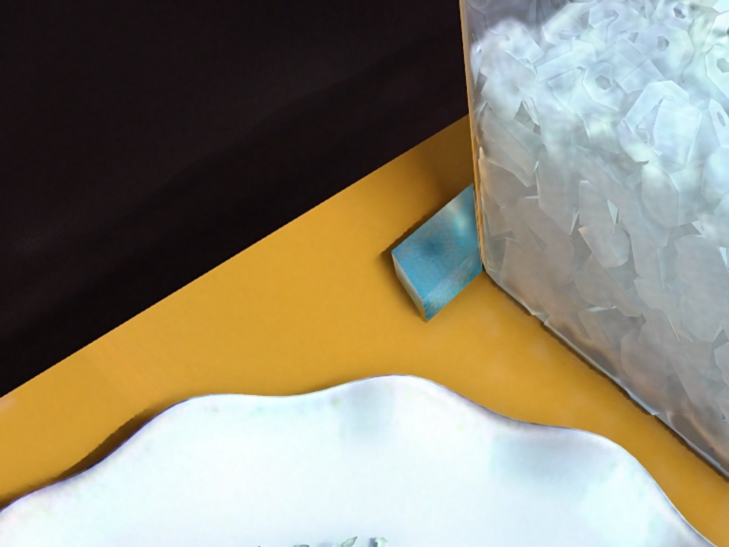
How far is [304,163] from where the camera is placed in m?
1.096

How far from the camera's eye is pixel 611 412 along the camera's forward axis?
486 mm

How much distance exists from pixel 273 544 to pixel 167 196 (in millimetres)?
580

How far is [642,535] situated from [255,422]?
0.090 m

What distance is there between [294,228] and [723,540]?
13.7 cm

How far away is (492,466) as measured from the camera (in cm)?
45.7

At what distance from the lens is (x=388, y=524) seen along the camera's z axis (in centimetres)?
45.8

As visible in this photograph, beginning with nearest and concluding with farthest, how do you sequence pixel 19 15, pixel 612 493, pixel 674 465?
pixel 612 493, pixel 674 465, pixel 19 15

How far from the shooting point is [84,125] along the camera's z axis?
0.941 meters

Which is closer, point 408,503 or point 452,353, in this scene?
point 408,503

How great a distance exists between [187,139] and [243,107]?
37mm

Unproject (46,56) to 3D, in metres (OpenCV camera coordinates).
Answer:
(-0.140, -0.095, 0.894)

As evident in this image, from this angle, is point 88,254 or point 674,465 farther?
point 88,254

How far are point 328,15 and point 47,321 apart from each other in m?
0.209

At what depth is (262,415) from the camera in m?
0.461

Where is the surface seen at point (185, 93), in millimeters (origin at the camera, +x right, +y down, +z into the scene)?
(-86, -87, 983)

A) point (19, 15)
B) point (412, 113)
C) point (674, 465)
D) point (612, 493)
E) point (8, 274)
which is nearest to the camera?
point (612, 493)

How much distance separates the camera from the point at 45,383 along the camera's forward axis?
1.620 ft

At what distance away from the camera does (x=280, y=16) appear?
39.47 inches

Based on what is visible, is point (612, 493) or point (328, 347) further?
point (328, 347)

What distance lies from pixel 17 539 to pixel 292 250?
4.61 inches

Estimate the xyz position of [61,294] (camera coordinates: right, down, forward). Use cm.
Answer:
(-14.9, 1.1, 100.5)

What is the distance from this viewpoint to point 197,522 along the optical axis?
1.490ft
